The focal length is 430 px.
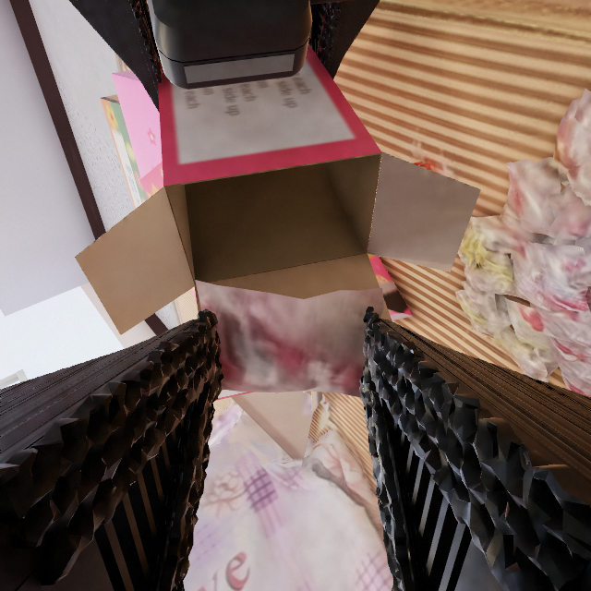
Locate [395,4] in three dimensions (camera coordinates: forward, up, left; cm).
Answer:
(26.4, 18.0, -6.2)

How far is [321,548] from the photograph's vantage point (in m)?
0.587

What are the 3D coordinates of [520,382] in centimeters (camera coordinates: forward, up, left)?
(5.1, -1.0, -2.7)

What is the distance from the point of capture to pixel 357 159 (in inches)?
6.78

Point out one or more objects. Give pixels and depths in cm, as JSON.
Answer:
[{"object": "thin rectangular wrapper", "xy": [265, 352], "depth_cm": 9.8}]

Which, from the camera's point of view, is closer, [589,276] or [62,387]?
[62,387]

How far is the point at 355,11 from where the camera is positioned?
0.568 ft

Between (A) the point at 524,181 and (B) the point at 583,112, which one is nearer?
(B) the point at 583,112

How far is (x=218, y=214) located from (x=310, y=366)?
0.127 m

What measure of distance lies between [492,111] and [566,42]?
1.85 inches

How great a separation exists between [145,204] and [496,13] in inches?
8.41

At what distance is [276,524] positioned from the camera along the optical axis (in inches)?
24.76

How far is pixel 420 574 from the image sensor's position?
70mm

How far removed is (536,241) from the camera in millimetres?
261

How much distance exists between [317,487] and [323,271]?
52.8 cm

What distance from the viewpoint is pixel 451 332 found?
37.0 cm

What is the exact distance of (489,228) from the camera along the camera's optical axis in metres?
0.279

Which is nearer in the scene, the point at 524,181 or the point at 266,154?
the point at 266,154
